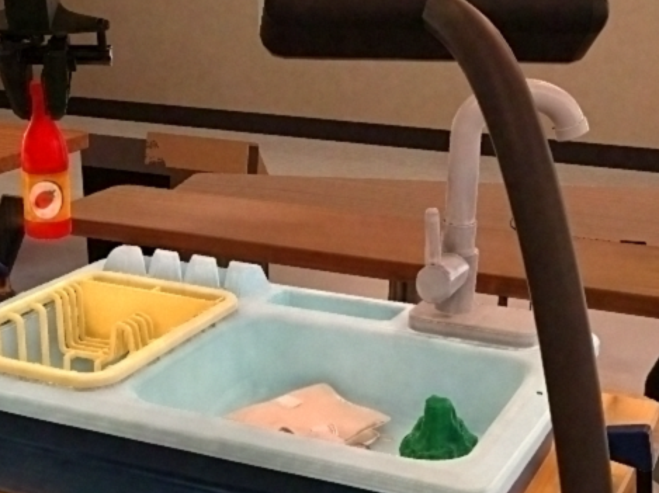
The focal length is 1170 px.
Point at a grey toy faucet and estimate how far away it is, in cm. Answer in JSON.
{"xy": [460, 235], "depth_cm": 76.4}
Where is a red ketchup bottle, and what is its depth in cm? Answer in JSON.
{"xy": [47, 204], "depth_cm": 82.1}
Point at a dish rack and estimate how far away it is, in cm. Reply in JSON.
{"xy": [148, 327], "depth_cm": 82.7}
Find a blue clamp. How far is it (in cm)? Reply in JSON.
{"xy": [638, 444], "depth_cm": 72.7}
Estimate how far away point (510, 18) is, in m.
0.310
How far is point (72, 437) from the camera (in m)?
0.685
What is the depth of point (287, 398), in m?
0.760
